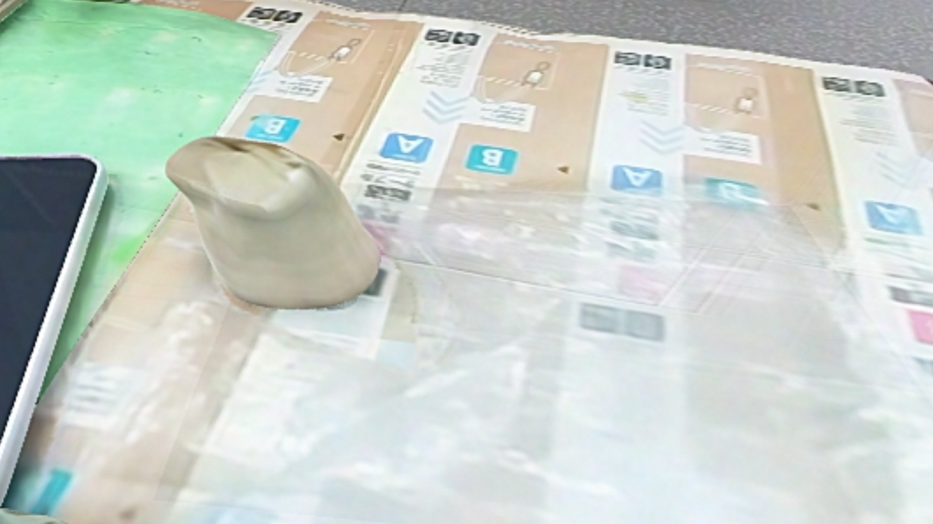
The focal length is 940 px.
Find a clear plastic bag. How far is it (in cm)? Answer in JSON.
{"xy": [559, 329], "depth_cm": 30.4}
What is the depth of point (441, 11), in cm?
218.1
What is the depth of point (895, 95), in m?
0.447
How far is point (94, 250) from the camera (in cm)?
33.5
